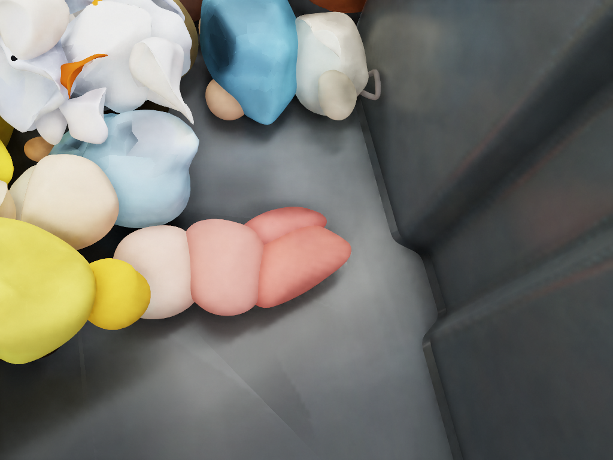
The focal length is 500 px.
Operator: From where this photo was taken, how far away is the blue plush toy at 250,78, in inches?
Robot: 6.4 inches
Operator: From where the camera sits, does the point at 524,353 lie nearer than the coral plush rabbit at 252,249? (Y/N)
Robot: Y
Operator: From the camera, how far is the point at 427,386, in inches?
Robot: 6.2 inches
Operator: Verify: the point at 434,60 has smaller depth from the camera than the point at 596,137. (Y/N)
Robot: N
